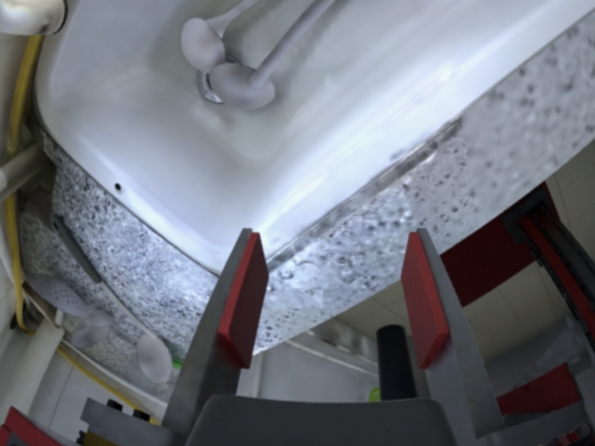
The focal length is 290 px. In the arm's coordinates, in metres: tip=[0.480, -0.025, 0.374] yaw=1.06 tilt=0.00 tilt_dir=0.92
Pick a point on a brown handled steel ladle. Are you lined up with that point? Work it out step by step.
Brown handled steel ladle: pixel (196, 37)
Where the gripper would land: (336, 91)
Offset right in the image ≈ -0.172 m
Offset up in the image ≈ 0.092 m
Image right, in the arm's axes = (cos(yaw), sin(yaw)) = (cos(1.06), sin(1.06)) = (0.489, 0.872)
Image up, in the arm's axes = (-sin(yaw), cos(yaw)) = (-0.872, 0.489)
Move = offset right × image right + offset up × image up = -0.172 × (0.489, 0.872) + 0.092 × (-0.872, 0.489) = (-0.164, -0.105) m
Target = tip + move = (0.480, -0.025) + (-0.164, -0.105) = (0.316, -0.130) m
Distance to move = √((-0.164)² + (-0.105)²) = 0.195 m
Lined up (within 0.02 m)? 0.195 ≥ 0.02, so no
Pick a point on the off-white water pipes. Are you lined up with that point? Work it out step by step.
Off-white water pipes: pixel (34, 154)
Where the gripper would land: (336, 91)
Offset right in the image ≈ -0.395 m
Offset up in the image ≈ 0.011 m (measured parallel to the ground, though from here the point appears below the landing spot)
Image right, in the arm's axes = (cos(yaw), sin(yaw)) = (cos(1.06), sin(1.06)) = (0.489, 0.872)
Image up, in the arm's axes = (-sin(yaw), cos(yaw)) = (-0.872, 0.489)
Move = offset right × image right + offset up × image up = -0.395 × (0.489, 0.872) + 0.011 × (-0.872, 0.489) = (-0.203, -0.339) m
Target = tip + move = (0.480, -0.025) + (-0.203, -0.339) = (0.277, -0.364) m
Distance to move = √((-0.203)² + (-0.339)²) = 0.395 m
Lined up (within 0.02 m)? 0.395 ≥ 0.02, so no
